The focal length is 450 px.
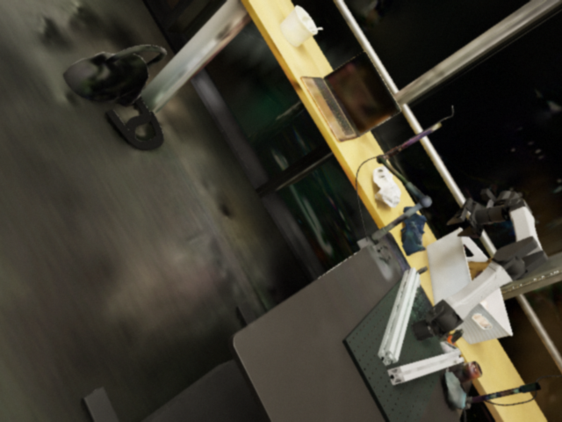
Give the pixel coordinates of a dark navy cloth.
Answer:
(413, 227)

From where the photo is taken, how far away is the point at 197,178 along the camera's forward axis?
2243 millimetres

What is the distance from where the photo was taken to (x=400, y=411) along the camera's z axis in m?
1.195

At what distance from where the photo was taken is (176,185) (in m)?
2.106

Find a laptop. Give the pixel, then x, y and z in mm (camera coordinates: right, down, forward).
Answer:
[348, 112], at (288, -420, 1960)

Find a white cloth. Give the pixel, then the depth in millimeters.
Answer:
(387, 197), 1739 millimeters

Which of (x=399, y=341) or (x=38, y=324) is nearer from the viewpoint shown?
(x=399, y=341)

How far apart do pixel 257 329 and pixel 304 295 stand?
21.0cm

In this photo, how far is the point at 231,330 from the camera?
1.949 metres

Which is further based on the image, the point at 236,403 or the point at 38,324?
the point at 236,403

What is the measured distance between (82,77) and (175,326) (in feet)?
3.571

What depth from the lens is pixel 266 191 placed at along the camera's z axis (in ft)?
8.354

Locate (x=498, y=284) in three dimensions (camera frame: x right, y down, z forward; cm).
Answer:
(66.4, 22.4, 140.6)

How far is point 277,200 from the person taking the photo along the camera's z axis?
8.668 feet

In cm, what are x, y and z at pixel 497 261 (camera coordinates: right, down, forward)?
(66.4, 15.5, 141.2)

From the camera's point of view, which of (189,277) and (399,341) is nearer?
(399,341)

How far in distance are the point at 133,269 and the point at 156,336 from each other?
0.266 metres

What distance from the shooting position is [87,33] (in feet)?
6.997

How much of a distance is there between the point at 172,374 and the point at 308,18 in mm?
1528

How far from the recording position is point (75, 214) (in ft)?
5.367
